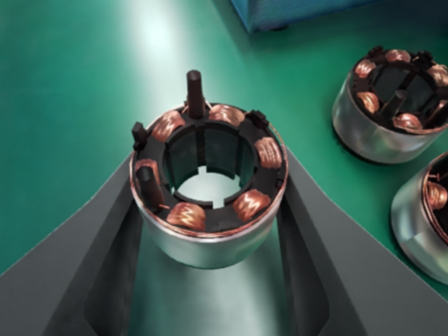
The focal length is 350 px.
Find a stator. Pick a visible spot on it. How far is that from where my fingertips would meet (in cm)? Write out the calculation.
Where the fingertips would meet: at (209, 158), depth: about 13.0 cm
Stator: at (224, 243), depth: about 9.9 cm
Forward = object depth - fingertip depth = 9.9 - 13.0 = -3.1 cm
Right of the fingertips: about 0.5 cm
Down from the fingertips: about 2.1 cm
Total distance = sqrt(forward^2 + right^2 + down^2) = sqrt((-3.1)^2 + 0.5^2 + 2.1^2) = 3.8 cm
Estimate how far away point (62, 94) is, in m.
0.202
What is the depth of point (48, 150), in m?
0.183
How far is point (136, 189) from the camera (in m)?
0.103
